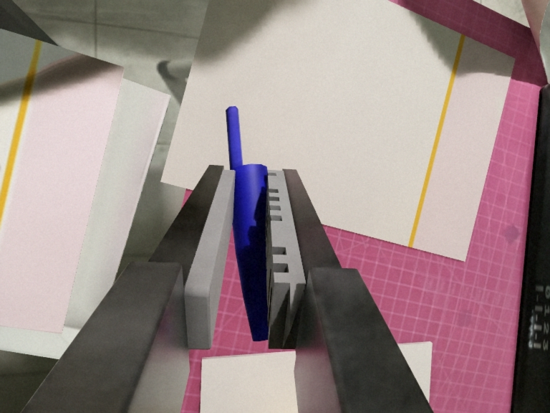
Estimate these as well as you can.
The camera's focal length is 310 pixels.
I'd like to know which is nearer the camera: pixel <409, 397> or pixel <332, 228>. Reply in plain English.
Should be pixel <409, 397>.

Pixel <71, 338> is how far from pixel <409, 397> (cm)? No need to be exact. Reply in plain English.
Close to 19 cm.

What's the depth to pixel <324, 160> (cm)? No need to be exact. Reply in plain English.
19 cm, roughly.

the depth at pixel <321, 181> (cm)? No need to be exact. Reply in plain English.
About 19 cm.

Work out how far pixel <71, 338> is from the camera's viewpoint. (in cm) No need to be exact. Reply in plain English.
Close to 17 cm.

